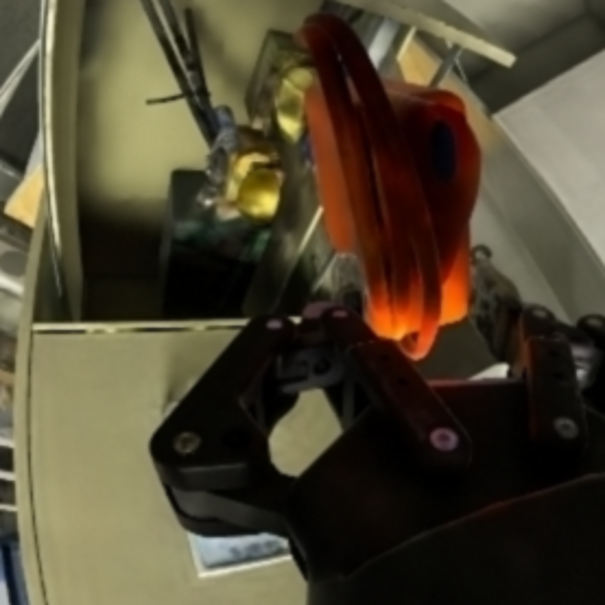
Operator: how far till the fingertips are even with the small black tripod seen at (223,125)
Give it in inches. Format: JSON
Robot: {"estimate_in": 9.4}
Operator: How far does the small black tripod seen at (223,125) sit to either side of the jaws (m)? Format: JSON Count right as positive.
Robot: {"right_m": -0.135}
